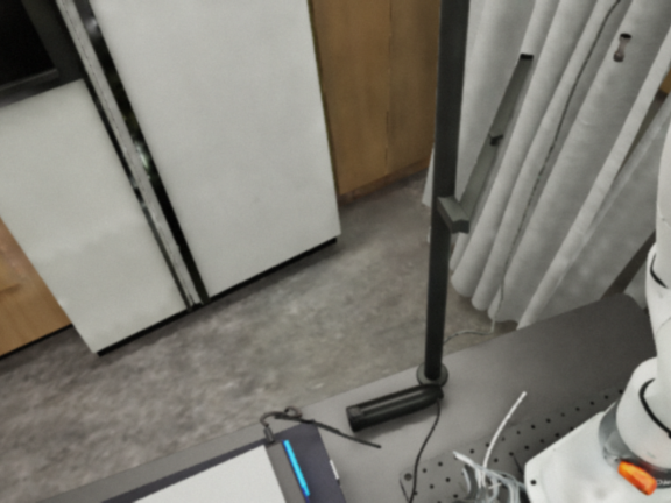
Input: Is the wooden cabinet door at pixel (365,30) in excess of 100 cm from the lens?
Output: Yes.
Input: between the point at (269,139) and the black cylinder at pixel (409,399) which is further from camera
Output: The point at (269,139).
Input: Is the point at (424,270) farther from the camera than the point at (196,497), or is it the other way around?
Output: The point at (424,270).
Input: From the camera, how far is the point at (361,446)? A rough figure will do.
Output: 102 cm.
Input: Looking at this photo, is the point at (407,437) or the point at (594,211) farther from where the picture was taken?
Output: The point at (594,211).
